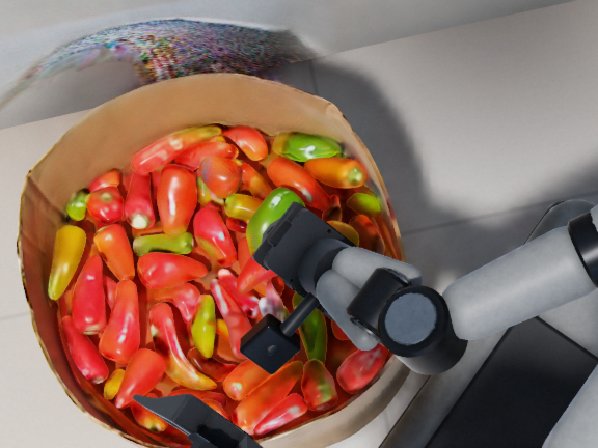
(1) How far away from the viewer does the orange pepper near (106, 239) sit (feet)? Use a full sentence.
Solution: The orange pepper near (106, 239) lies at roughly 6.2 feet from the camera.
(2) Verify: the spot at pixel (507, 283) has smaller depth from the camera than the spot at pixel (130, 407).
Solution: yes
(3) Farther one, the spot at pixel (238, 420) or the spot at pixel (236, 427)? Use a full sentence.
Solution: Ranking the spot at pixel (238, 420) and the spot at pixel (236, 427) by depth, the farther comes out as the spot at pixel (238, 420).
(4) What's the depth to the spot at pixel (261, 89) (feet)? Use a full sentence.
Solution: Seen from the camera, the spot at pixel (261, 89) lies at a depth of 6.0 feet.
(5) Please report the distance between the lens and the spot at pixel (120, 160). Use feet. Use a full sentence.
Solution: In this image, the depth of the spot at pixel (120, 160) is roughly 6.4 feet.
(6) Looking at this photo, what's the depth of the spot at pixel (198, 425) (feet)? Use a full sentence.
Solution: In camera coordinates, the spot at pixel (198, 425) has a depth of 3.7 feet.
(7) How far is it from the spot at pixel (236, 427) over to the orange pepper near (106, 239) (feet)? Reply in plain English.
Solution: Straight-line distance, the spot at pixel (236, 427) to the orange pepper near (106, 239): 2.6 feet.
